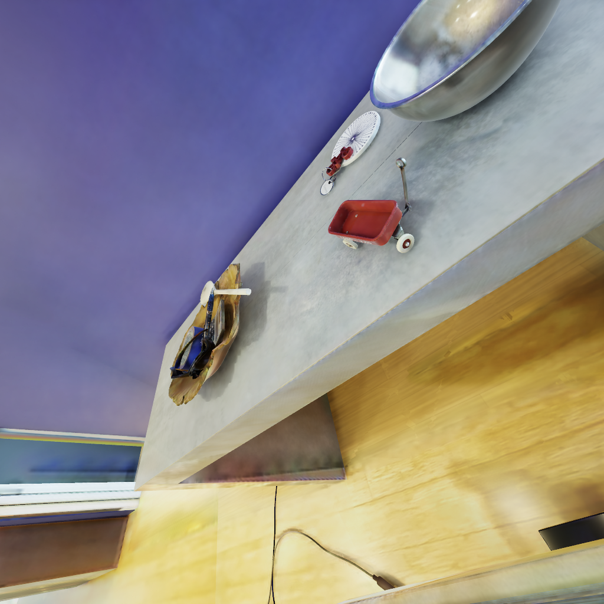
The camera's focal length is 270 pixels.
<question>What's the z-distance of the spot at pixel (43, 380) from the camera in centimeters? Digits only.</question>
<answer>97.1</answer>
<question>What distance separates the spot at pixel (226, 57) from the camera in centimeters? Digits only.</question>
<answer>46.1</answer>
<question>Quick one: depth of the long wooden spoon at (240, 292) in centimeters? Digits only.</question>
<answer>45.1</answer>
